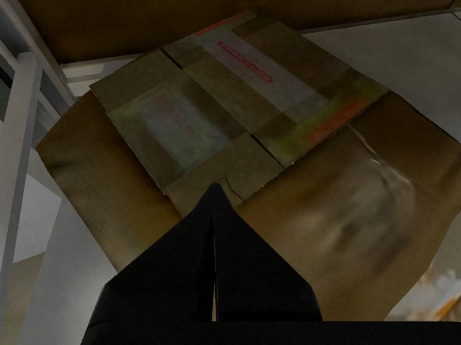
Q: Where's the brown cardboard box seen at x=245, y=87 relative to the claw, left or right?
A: Right
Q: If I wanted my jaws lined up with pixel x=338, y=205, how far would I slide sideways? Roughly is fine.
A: Right by 9 centimetres
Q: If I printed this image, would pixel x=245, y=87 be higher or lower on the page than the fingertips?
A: Higher
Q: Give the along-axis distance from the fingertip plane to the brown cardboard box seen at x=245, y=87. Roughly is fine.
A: Around 16 centimetres
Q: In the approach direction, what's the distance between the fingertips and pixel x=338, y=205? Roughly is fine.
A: Around 5 centimetres
